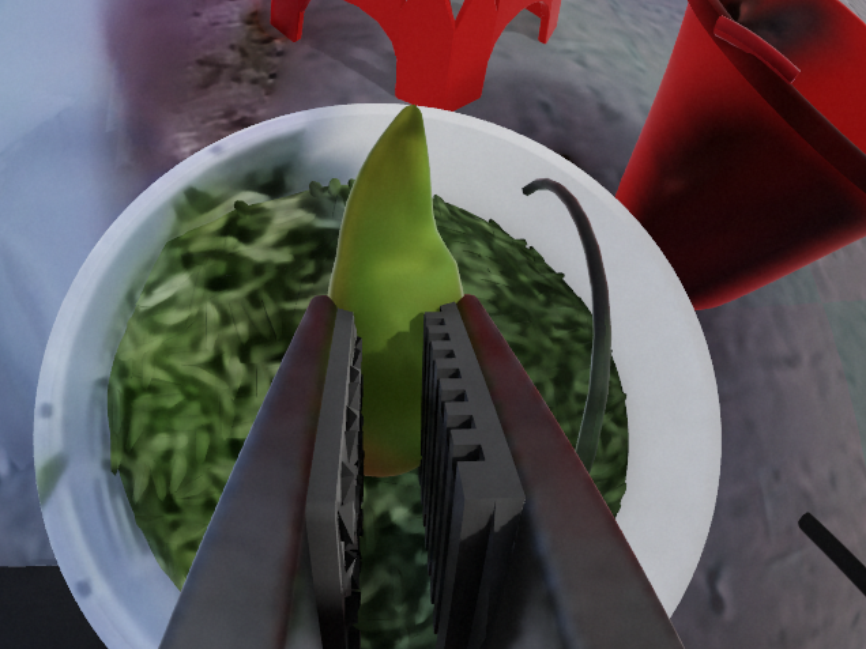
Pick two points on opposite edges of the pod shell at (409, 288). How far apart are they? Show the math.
Real span ≈ 1.6 cm
Edges: (335, 304), (460, 278)
Span in the image = √((460 − 335)² + (304 − 278)²) = 128 px
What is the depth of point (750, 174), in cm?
32.2
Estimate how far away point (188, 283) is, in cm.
32.5
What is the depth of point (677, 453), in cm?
28.6
